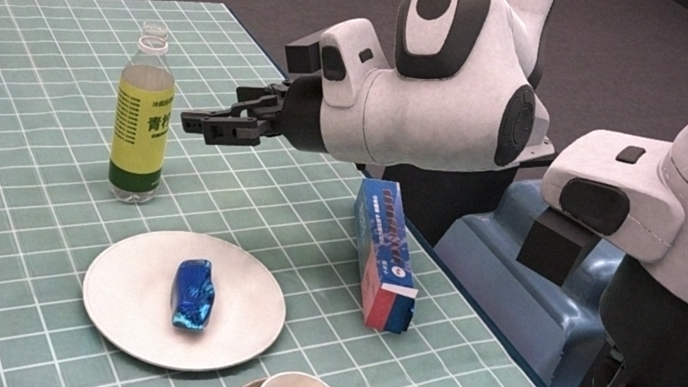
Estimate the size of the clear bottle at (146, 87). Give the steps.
Physical span ≈ 21.1 cm
Opposite edges: (132, 201), (155, 20)
Span in pixels = √((155 − 132)² + (201 − 20)²) = 182 px
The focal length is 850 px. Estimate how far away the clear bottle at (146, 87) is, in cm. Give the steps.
Distance = focal length × physical span / span in pixels = 850 × 21.1 / 182 = 98.5 cm
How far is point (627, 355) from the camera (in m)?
0.409
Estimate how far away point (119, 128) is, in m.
0.940
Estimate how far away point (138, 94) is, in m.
0.907
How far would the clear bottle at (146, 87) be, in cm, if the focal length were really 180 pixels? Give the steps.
Distance = focal length × physical span / span in pixels = 180 × 21.1 / 182 = 20.9 cm
